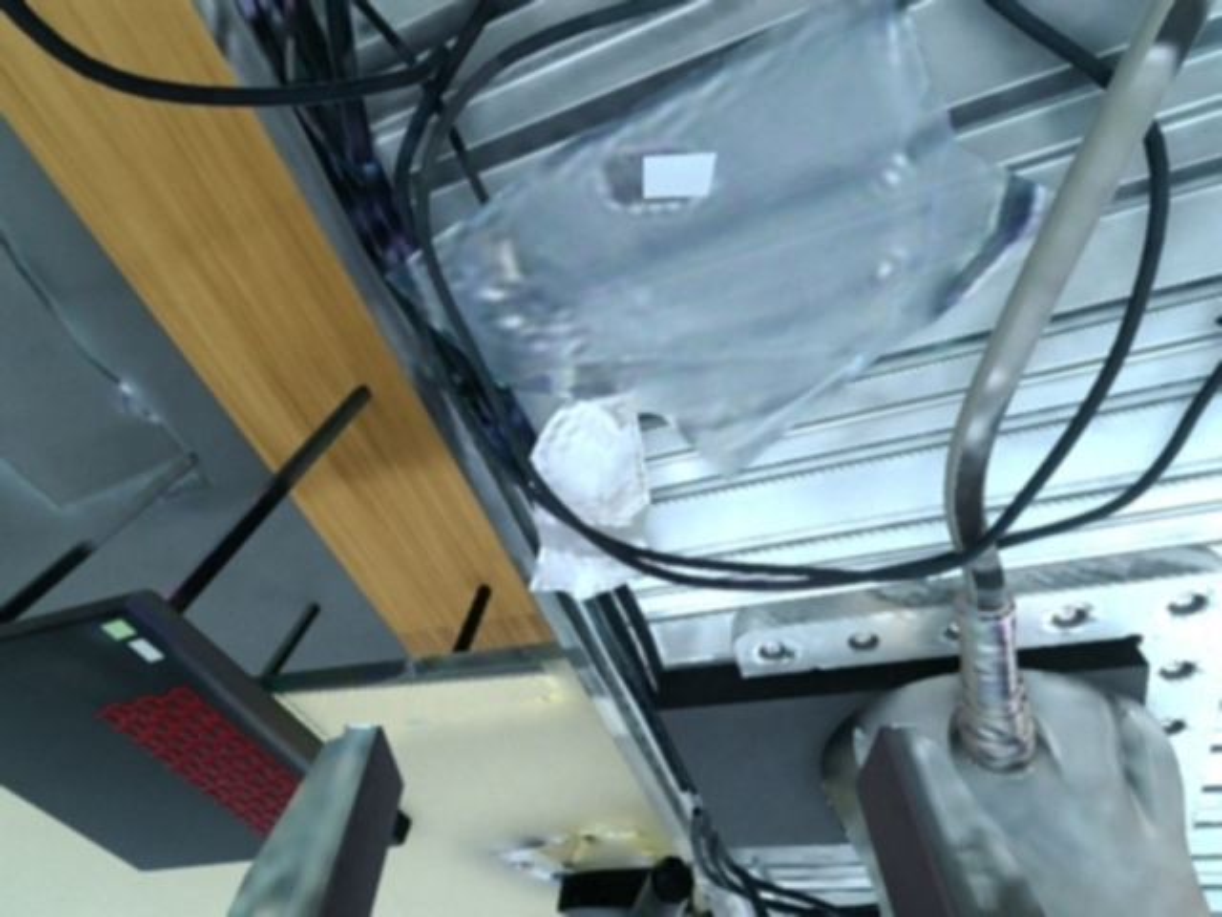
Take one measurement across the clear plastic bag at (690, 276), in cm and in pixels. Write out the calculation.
Real size ≈ 16.9 cm
Opposite edges: (536, 393), (941, 89)
Size in pixels = √((941 - 536)² + (393 - 89)²) = 506 px
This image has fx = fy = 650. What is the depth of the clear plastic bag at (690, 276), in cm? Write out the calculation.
Distance = focal length · real size / size in pixels = 650 · 16.9 / 506 = 21.7 cm
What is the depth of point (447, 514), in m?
1.357
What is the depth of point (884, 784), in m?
0.105
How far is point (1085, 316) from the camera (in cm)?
24.7
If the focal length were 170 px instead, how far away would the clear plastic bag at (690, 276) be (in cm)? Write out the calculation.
Distance = focal length · real size / size in pixels = 170 · 16.9 / 506 = 5.7 cm
